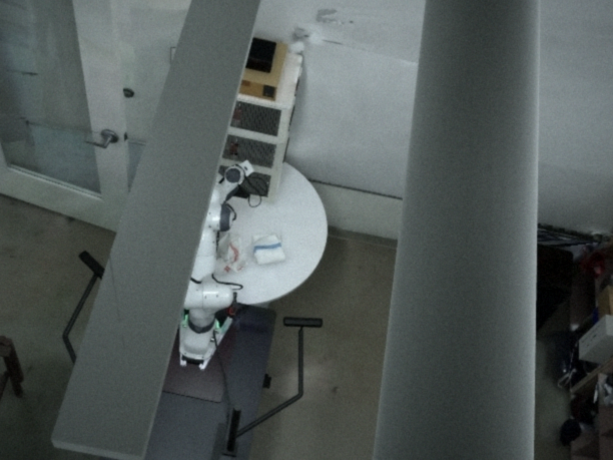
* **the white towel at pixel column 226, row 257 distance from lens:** 395 centimeters
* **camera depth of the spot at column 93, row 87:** 377 centimeters
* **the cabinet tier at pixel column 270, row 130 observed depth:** 377 centimeters
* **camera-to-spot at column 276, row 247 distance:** 411 centimeters
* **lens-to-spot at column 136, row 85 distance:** 415 centimeters
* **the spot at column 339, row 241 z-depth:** 509 centimeters
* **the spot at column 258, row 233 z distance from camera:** 419 centimeters
